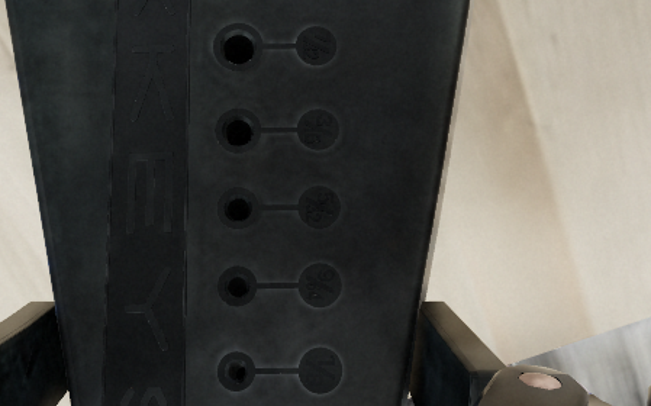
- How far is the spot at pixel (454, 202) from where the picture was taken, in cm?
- Around 21.6 centimeters.
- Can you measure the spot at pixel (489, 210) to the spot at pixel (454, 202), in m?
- Straight line: 0.015 meters.
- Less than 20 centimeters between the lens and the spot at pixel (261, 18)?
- yes
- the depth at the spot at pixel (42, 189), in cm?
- Around 10.1 centimeters.
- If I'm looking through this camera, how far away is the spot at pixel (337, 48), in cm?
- I'd estimate 11.1 centimeters.
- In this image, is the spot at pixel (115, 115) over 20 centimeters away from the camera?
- no
